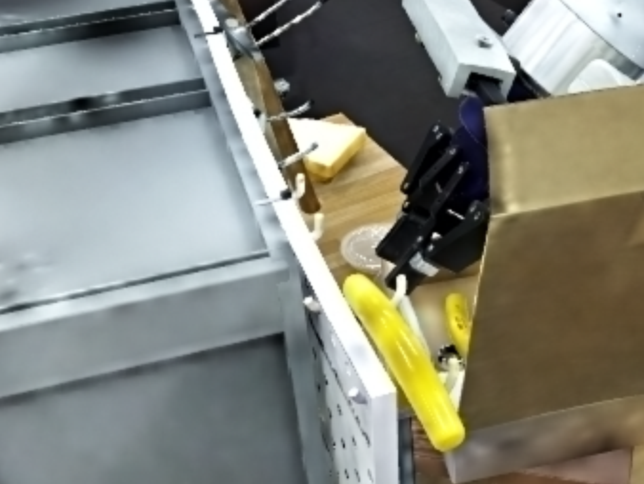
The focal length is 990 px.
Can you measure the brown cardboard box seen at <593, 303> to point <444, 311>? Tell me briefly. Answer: Somewhere around 11.4 inches.
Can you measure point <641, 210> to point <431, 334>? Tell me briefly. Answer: Somewhere around 13.6 inches.
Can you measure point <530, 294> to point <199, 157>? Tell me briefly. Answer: Somewhere around 8.7 inches.
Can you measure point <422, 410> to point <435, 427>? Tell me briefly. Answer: Somewhere around 0.5 inches.
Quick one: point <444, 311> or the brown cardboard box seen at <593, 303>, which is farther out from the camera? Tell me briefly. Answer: Point <444, 311>.
